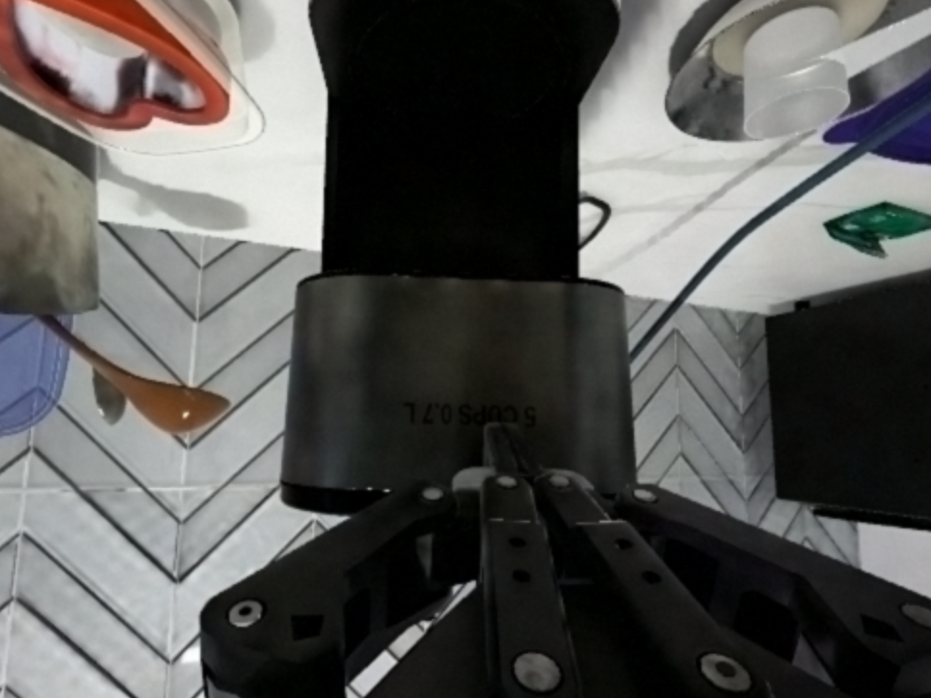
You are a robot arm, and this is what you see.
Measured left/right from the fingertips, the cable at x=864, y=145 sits 25.9 cm right.
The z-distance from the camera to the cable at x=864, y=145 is 33.2 cm.
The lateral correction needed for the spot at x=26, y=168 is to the left.
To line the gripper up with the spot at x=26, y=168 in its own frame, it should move 28.3 cm left and 10.0 cm up.
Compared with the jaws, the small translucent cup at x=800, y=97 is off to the right.
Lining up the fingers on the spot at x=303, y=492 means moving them 6.6 cm left and 2.0 cm down.
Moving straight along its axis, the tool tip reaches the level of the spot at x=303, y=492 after 0.9 cm.
